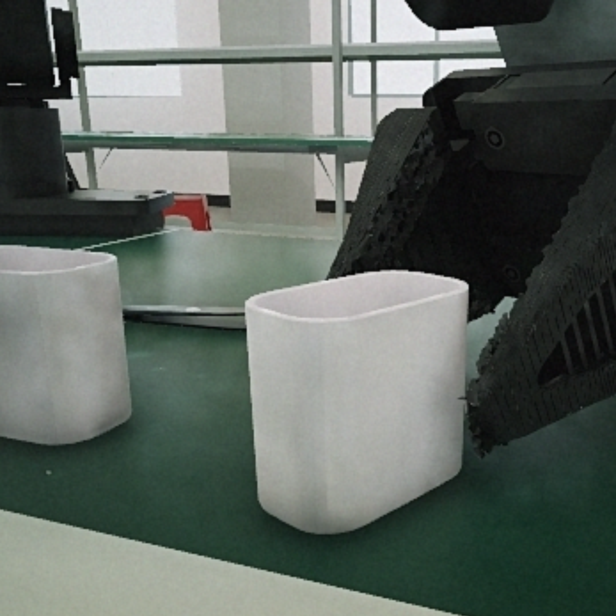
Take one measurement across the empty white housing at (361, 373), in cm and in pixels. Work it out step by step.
Actual size: about 5.5 cm
Endpoints: (355, 275), (371, 521)
Size in the image = sqrt((371 - 355)^2 + (521 - 275)^2) = 247 px
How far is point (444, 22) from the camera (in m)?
0.19
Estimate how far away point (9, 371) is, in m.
0.17
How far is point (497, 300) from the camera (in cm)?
24.0
